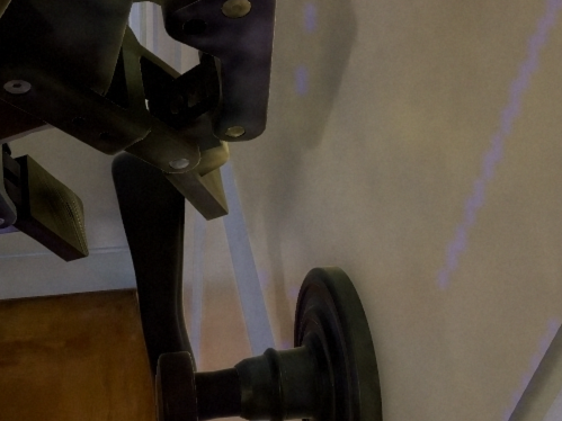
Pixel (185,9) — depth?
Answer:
~16.0 centimeters.
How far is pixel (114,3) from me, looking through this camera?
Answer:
~15.9 centimeters.
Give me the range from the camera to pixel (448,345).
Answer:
~15.9 centimeters.
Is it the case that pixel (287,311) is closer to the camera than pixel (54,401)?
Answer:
Yes.
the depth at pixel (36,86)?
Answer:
~16.5 centimeters.
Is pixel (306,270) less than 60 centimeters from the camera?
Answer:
Yes.
